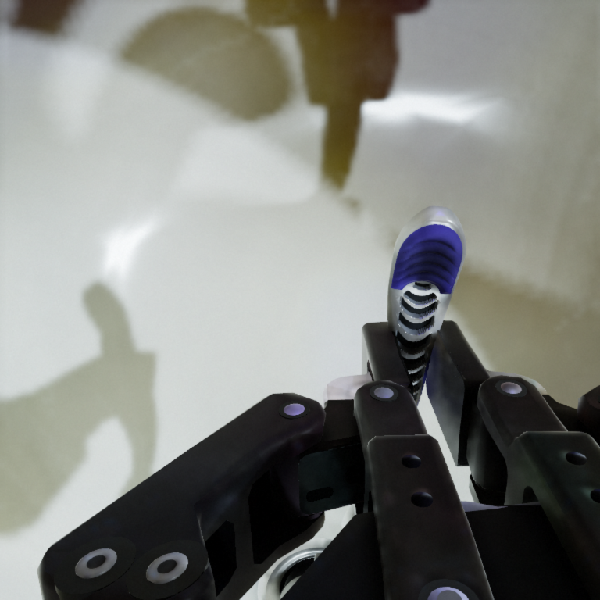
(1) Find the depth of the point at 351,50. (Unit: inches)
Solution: roughly 7.1 inches
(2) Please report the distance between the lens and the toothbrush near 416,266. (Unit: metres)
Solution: roughly 0.146 metres
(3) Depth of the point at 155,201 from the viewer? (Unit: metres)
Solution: roughly 0.209 metres
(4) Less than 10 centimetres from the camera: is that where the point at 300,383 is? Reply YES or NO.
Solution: NO
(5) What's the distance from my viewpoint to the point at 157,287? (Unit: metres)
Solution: roughly 0.232 metres
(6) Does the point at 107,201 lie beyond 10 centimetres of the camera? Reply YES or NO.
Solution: YES
